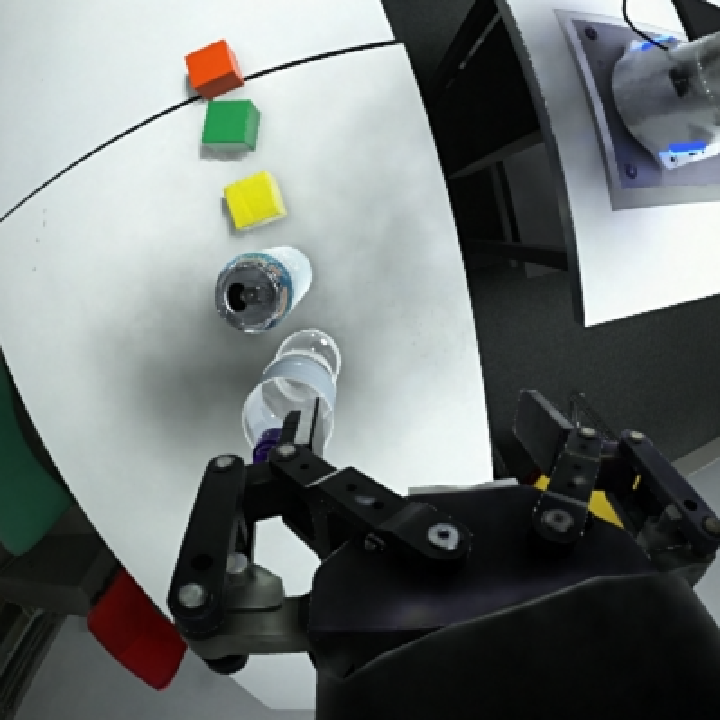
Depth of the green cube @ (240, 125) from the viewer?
33.0 cm
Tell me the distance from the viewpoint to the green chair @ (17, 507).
65.4 cm
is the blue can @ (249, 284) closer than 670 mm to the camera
yes
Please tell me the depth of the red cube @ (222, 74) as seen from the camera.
30.9 cm
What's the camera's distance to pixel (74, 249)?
40.8 cm
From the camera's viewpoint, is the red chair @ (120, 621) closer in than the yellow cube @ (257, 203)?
no
